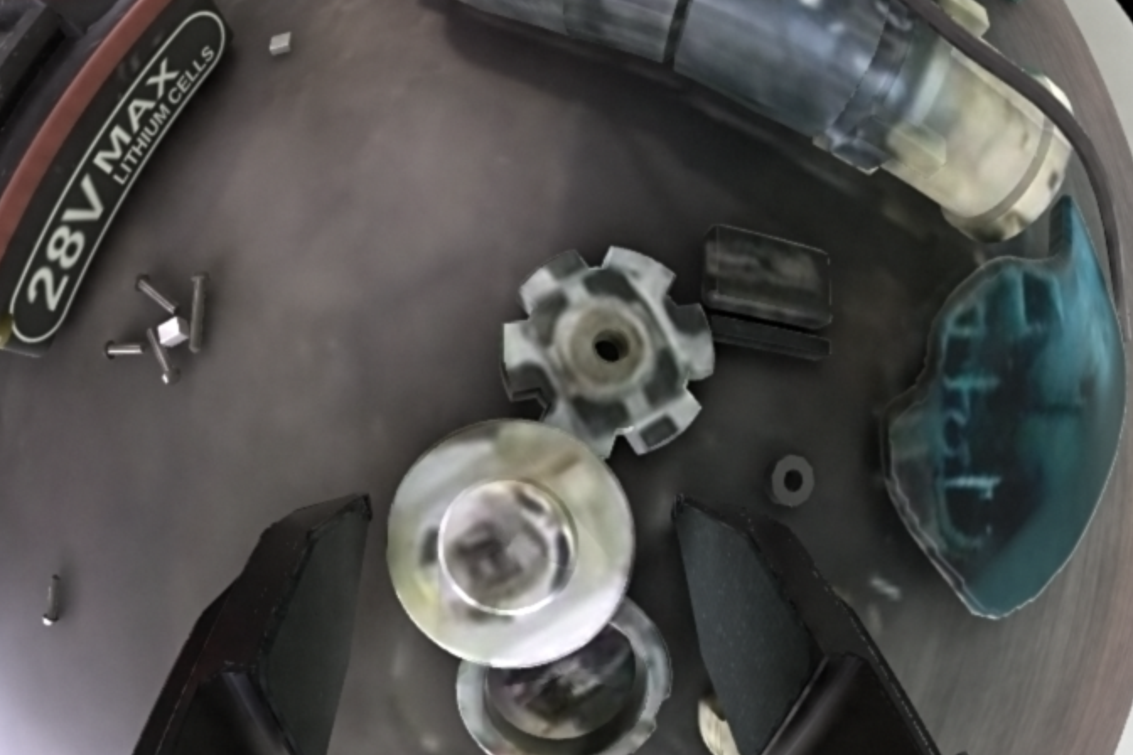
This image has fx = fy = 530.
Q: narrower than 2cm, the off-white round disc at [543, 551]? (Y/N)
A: N
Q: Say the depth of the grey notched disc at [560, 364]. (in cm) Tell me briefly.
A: I'd estimate 9.8cm.
